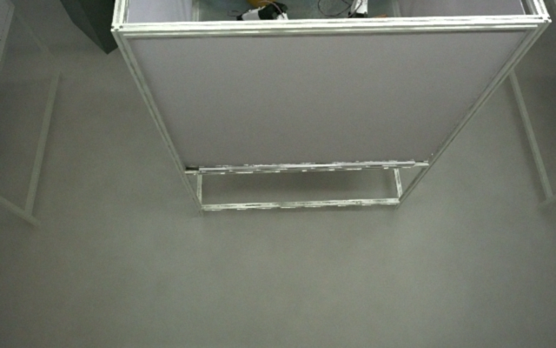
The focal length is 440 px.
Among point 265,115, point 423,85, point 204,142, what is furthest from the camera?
point 204,142

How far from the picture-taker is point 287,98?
5.353 ft

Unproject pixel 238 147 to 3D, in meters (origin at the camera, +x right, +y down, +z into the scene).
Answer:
(-0.179, -0.120, 1.976)

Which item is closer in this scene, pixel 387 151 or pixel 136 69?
pixel 136 69

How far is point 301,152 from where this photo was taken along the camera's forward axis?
205.2 cm

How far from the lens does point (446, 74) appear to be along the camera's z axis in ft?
5.030

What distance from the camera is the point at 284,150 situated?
6.626ft

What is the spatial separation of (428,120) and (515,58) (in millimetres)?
444

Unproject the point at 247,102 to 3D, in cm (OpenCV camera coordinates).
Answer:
(-11.6, -27.0, 164.2)

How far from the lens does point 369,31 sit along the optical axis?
1291 millimetres

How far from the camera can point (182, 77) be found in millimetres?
1488

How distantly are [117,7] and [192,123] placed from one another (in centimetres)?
57.3

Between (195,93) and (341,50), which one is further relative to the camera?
(195,93)

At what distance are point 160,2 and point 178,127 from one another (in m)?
0.496

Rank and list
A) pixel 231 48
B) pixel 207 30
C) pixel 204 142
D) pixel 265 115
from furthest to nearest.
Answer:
pixel 204 142
pixel 265 115
pixel 231 48
pixel 207 30

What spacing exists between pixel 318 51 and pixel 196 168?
0.989 m

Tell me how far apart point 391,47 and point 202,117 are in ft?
2.495

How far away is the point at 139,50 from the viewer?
1354 millimetres

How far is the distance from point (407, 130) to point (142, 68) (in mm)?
1119

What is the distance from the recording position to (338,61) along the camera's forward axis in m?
1.442

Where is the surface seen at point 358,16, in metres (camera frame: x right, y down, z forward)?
(0.372, -0.725, 2.016)

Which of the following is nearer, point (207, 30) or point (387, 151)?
point (207, 30)

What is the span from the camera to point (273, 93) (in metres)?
1.597
